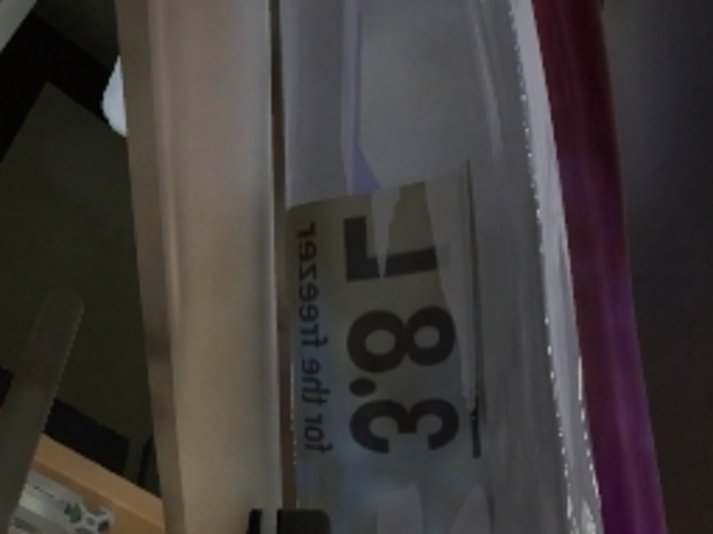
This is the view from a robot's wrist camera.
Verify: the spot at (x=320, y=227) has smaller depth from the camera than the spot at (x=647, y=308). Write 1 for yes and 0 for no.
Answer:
1
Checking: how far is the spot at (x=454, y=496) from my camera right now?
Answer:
13.3 centimeters
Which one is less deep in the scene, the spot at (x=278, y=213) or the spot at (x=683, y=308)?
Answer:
the spot at (x=683, y=308)
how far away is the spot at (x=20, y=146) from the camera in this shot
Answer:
145.9 centimeters
